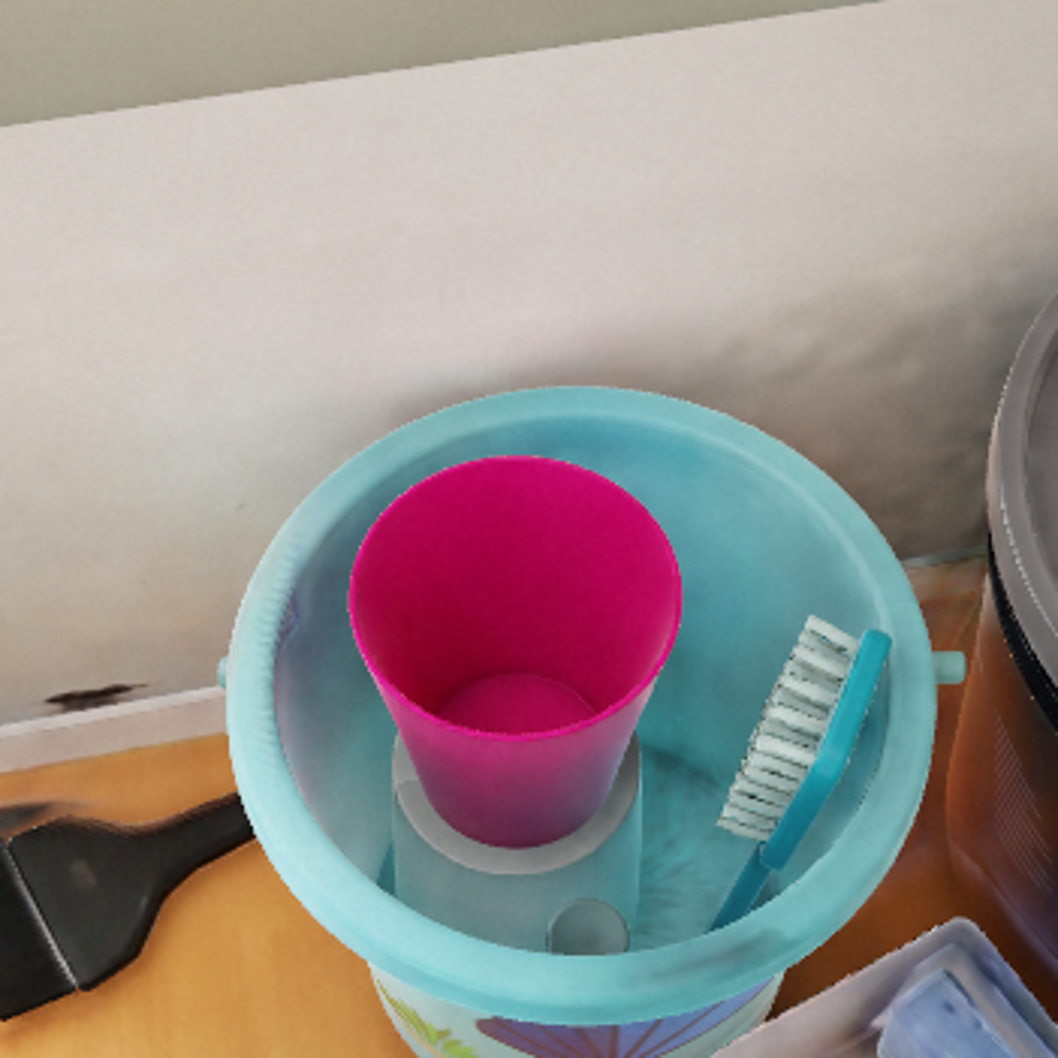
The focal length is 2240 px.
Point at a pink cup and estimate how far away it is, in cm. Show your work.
Location: (522, 703)
Endpoints: (455, 466), (605, 795)
Apparent size = √((605 − 455)² + (795 − 466)²) = 362 px
Physical size ≈ 10.5 cm
Distance from the camera = focal length × physical size ÷ apparent size = 2240 × 10.5 ÷ 362 = 65.0 cm
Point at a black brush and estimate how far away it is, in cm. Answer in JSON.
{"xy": [100, 914], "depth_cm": 74.7}
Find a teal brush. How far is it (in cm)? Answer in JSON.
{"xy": [824, 703], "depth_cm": 59.5}
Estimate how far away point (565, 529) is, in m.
0.643
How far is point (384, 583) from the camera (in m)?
0.624
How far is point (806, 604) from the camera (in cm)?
67.5
